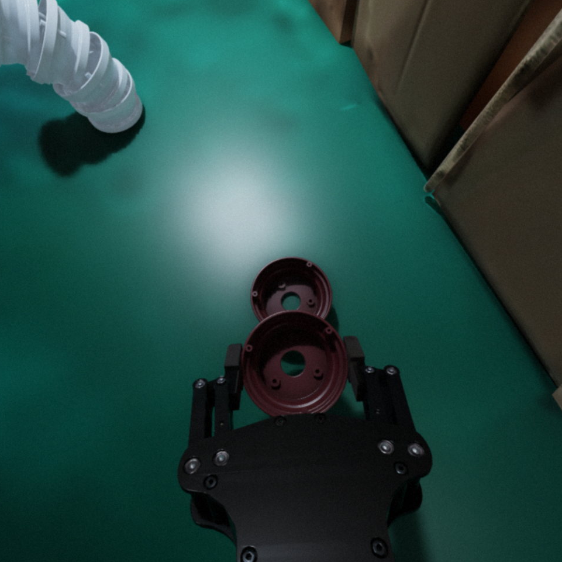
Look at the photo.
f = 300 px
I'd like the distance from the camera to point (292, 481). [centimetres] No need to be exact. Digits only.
10
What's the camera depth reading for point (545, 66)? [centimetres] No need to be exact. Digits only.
16
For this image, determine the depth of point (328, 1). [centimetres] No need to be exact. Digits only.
30
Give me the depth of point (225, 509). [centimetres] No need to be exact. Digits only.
9
